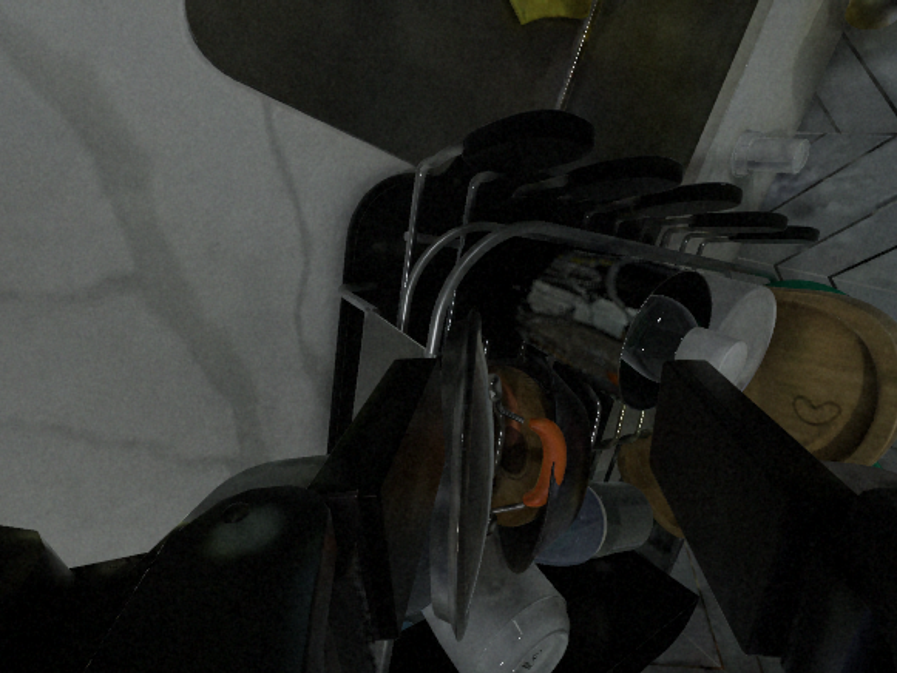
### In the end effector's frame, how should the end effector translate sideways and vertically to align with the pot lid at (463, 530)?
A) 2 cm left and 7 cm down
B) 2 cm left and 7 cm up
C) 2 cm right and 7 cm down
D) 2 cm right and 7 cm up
A

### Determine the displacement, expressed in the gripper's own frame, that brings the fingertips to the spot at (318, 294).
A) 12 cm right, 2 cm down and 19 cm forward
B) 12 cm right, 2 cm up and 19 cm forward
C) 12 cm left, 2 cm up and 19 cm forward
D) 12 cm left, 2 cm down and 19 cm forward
D

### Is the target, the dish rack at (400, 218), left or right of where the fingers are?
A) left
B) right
A

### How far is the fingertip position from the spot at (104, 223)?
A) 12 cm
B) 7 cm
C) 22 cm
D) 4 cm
C

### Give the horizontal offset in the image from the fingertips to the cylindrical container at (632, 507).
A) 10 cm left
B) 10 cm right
B

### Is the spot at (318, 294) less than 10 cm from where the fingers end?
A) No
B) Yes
A

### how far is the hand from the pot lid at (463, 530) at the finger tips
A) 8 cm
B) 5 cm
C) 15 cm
A

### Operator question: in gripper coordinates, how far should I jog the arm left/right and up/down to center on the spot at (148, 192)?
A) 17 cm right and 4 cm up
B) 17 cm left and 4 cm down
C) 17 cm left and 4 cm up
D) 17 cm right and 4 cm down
C

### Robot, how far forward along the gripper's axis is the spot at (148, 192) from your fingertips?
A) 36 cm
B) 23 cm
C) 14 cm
C

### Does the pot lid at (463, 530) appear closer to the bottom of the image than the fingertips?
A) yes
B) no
A

